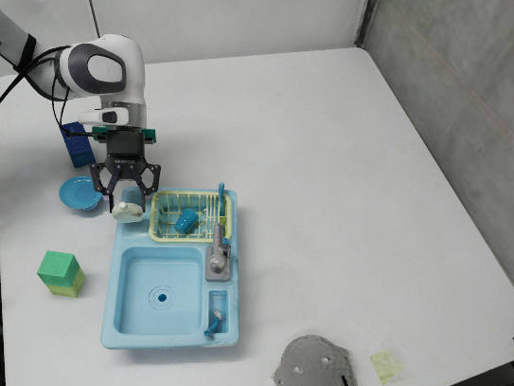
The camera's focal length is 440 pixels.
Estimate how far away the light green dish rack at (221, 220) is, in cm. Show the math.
Physical size ≈ 18.3 cm
Opposite edges: (150, 216), (231, 216)
Apparent size = 231 - 150 = 81 px
Depth = focal length * physical size / apparent size = 440 * 18.3 / 81 = 99.4 cm
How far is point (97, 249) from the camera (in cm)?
105.8
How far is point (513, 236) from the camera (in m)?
1.178
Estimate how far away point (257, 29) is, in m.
1.458
